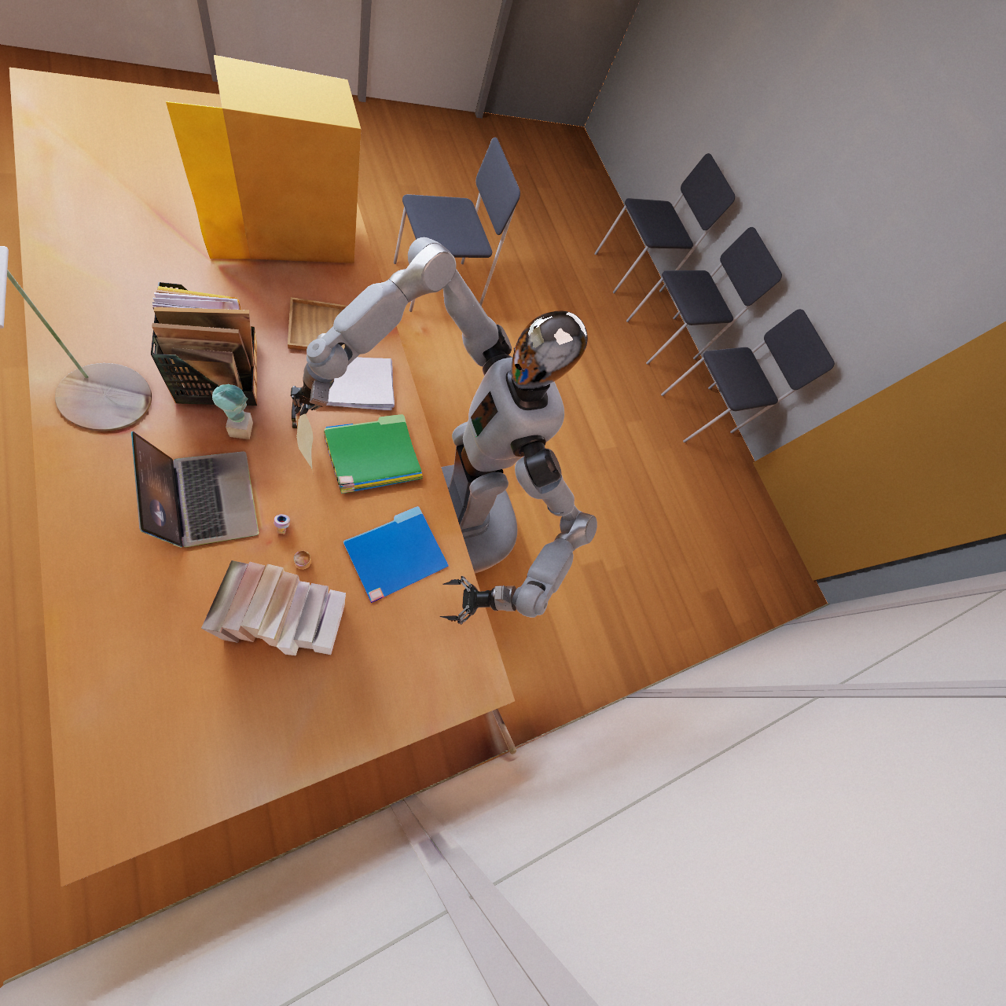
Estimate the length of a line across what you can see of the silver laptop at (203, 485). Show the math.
Real size ≈ 33.5 cm
Edge pixels: (136, 491), (250, 481)
Size in the image = √((250 - 136)² + (491 - 481)²) = 114 px
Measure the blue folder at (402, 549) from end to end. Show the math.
Real size ≈ 29.5 cm
Edge pixels: (357, 572), (433, 535)
Size in the image = √((433 - 357)² + (572 - 535)²) = 85 px
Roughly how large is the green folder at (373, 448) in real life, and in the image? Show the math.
Real size ≈ 30.1 cm
Edge pixels: (331, 458), (411, 441)
Size in the image = √((411 - 331)² + (458 - 441)²) = 82 px
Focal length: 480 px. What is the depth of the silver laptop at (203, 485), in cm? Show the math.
Depth = focal length · real size / size in the image = 480 · 33.5 / 114 = 141.1 cm
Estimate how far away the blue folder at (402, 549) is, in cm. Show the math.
Depth = focal length · real size / size in the image = 480 · 29.5 / 85 = 166.6 cm
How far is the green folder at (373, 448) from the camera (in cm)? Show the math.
Depth = focal length · real size / size in the image = 480 · 30.1 / 82 = 176.2 cm
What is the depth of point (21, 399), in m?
2.172
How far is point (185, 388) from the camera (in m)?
1.575
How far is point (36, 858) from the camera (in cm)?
167.1
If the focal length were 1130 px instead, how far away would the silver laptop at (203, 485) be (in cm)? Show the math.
Depth = focal length · real size / size in the image = 1130 · 33.5 / 114 = 332.1 cm
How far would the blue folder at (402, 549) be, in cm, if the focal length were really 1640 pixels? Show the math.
Depth = focal length · real size / size in the image = 1640 · 29.5 / 85 = 569.2 cm
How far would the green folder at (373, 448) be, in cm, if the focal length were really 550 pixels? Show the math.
Depth = focal length · real size / size in the image = 550 · 30.1 / 82 = 201.9 cm
